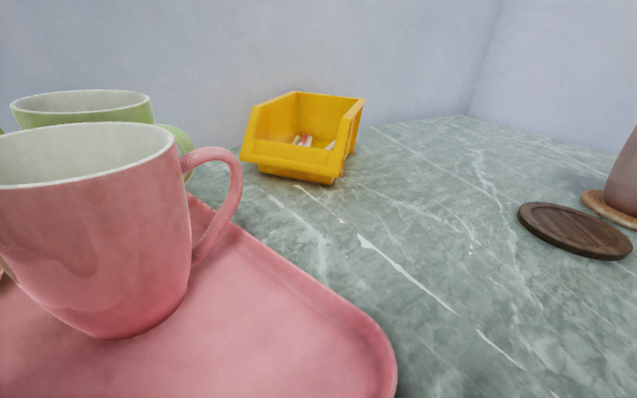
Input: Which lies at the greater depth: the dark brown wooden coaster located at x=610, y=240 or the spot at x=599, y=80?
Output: the spot at x=599, y=80
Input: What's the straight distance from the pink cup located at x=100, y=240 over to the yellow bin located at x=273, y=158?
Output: 21.5cm
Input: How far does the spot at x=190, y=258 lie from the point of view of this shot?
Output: 16.8cm
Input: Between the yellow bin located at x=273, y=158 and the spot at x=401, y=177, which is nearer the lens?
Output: the yellow bin located at x=273, y=158
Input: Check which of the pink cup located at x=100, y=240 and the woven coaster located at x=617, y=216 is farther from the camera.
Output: the woven coaster
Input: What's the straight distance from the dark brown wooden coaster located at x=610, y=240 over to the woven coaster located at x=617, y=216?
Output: 6.6cm
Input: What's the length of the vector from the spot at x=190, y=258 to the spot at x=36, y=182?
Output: 8.7cm
